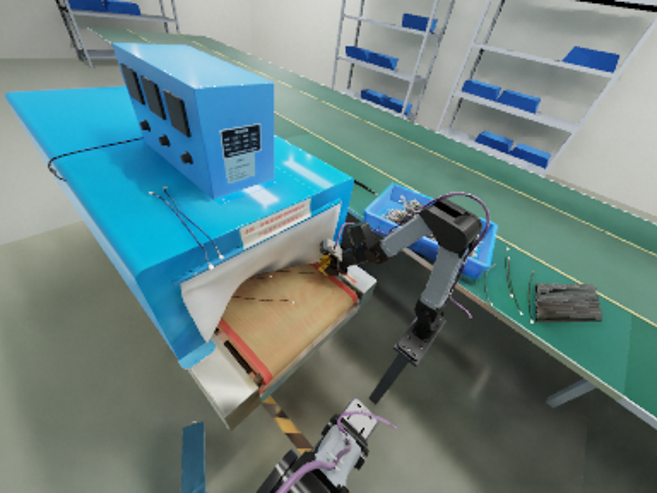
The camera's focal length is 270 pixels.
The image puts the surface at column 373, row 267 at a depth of 73.1 inches.
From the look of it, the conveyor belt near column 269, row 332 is 30.4 inches from the camera.
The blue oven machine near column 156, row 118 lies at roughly 25.9 inches from the camera.
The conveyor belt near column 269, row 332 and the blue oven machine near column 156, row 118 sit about 24.5 inches from each other.
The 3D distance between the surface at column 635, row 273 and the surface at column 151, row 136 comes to 69.2 inches.
